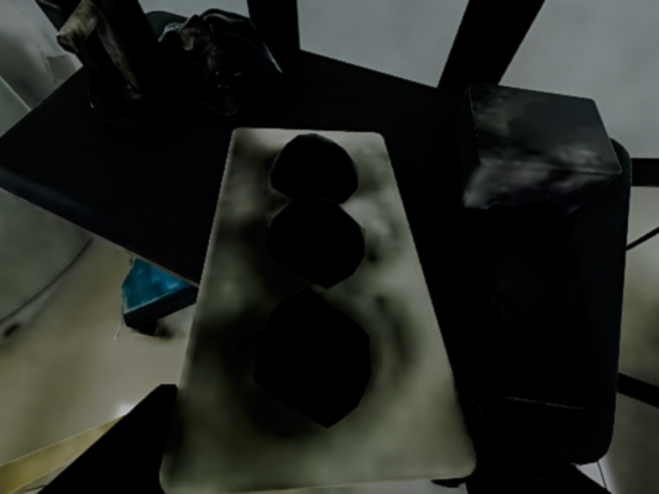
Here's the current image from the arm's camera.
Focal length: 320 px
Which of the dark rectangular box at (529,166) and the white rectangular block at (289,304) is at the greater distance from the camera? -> The dark rectangular box
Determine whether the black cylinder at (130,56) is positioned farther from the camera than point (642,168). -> No
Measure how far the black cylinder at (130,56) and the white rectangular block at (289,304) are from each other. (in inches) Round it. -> 9in
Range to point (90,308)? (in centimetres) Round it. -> 79cm
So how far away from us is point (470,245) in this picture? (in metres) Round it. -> 0.22m
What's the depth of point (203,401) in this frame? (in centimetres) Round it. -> 9cm
